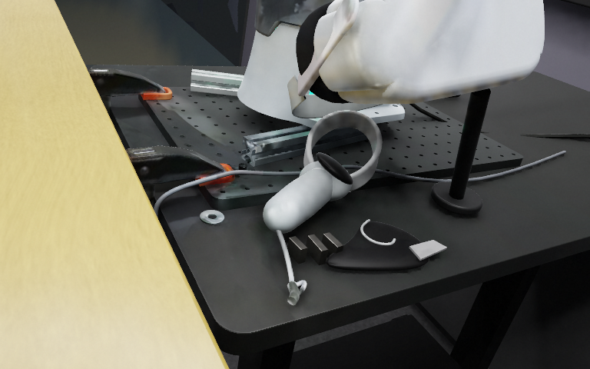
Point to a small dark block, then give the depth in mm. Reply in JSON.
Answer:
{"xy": [294, 244], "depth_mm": 389}

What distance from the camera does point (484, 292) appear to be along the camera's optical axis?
47.27 inches

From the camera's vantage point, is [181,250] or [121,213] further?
[181,250]

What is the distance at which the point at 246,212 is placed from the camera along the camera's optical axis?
0.446 meters

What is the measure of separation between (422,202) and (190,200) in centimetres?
24.9

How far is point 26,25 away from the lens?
62.0cm

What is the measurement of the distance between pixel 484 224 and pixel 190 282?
311 millimetres

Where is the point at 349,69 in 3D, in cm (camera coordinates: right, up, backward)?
(4.0, 8.6, -35.3)

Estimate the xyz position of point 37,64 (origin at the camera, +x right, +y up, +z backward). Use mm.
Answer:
(-276, 129, -506)

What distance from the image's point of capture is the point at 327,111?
52.8 cm

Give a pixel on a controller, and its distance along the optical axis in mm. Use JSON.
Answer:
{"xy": [286, 218], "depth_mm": 386}

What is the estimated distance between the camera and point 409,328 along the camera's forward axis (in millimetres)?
1375

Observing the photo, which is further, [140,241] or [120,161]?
[120,161]

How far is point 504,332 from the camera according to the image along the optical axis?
1.217m

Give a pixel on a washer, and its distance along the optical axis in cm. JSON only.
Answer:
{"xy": [206, 214], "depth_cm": 42.7}

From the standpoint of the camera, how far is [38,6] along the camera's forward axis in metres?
0.717

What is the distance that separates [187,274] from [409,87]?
0.723 ft

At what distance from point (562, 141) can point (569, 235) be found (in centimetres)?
33.9

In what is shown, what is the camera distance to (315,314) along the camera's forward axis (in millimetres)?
343

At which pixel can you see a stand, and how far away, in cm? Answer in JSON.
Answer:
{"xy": [456, 191], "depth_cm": 49.9}

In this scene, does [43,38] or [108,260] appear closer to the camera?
[108,260]
